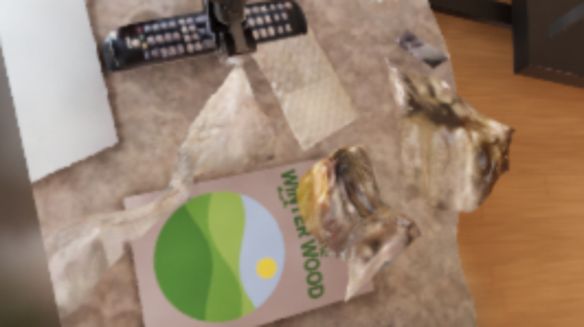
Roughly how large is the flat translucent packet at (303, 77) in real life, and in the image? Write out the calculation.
Actual size ≈ 12.3 cm
Edges: (283, 39), (332, 133)
Size in pixels = √((332 − 283)² + (133 − 39)²) = 106 px
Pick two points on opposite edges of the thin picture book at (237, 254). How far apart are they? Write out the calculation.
Actual size ≈ 17.7 cm
Edges: (136, 280), (313, 236)
Size in pixels = √((313 − 136)² + (280 − 236)²) = 182 px
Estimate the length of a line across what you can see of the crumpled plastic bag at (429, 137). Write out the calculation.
Actual size ≈ 12.0 cm
Edges: (404, 175), (457, 96)
Size in pixels = √((457 − 404)² + (175 − 96)²) = 95 px
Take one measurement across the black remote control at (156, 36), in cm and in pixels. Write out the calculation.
Actual size ≈ 4.7 cm
Edges: (153, 19), (161, 63)
Size in pixels = √((161 − 153)² + (63 − 19)²) = 45 px
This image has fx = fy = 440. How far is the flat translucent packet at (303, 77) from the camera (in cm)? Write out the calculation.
Distance = focal length × actual size / size in pixels = 440 × 12.3 / 106 = 51.1 cm
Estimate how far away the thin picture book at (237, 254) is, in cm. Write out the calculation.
Distance = focal length × actual size / size in pixels = 440 × 17.7 / 182 = 42.8 cm
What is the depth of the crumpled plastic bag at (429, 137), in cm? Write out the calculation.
Distance = focal length × actual size / size in pixels = 440 × 12.0 / 95 = 55.6 cm
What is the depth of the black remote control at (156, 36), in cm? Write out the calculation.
Distance = focal length × actual size / size in pixels = 440 × 4.7 / 45 = 46.0 cm
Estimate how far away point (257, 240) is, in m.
0.46
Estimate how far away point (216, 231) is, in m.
0.45
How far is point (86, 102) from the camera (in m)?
0.45
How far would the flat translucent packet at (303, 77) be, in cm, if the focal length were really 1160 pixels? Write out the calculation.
Distance = focal length × actual size / size in pixels = 1160 × 12.3 / 106 = 134.6 cm
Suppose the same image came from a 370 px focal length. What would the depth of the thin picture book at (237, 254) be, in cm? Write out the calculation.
Distance = focal length × actual size / size in pixels = 370 × 17.7 / 182 = 36.0 cm
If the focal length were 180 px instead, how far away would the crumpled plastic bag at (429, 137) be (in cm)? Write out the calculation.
Distance = focal length × actual size / size in pixels = 180 × 12.0 / 95 = 22.7 cm
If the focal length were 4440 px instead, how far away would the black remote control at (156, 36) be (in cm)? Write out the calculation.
Distance = focal length × actual size / size in pixels = 4440 × 4.7 / 45 = 463.7 cm
